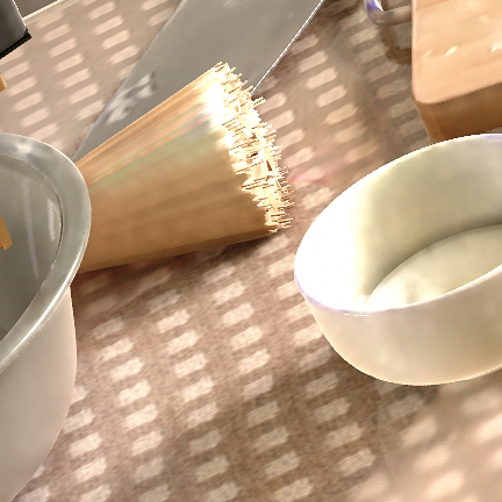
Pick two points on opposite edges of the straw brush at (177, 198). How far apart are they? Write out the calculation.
Actual size ≈ 6.2 cm
Edges: (158, 104), (188, 251)
Apparent size = √((188 − 158)² + (251 − 104)²) = 150 px
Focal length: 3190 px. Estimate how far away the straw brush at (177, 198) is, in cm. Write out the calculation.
Depth = focal length × actual size ÷ apparent size = 3190 × 6.2 ÷ 150 = 131.9 cm
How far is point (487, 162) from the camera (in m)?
1.20
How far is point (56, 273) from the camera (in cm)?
119.6
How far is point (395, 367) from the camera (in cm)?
114.5
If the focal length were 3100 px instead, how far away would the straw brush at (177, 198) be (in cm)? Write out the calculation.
Depth = focal length × actual size ÷ apparent size = 3100 × 6.2 ÷ 150 = 128.1 cm
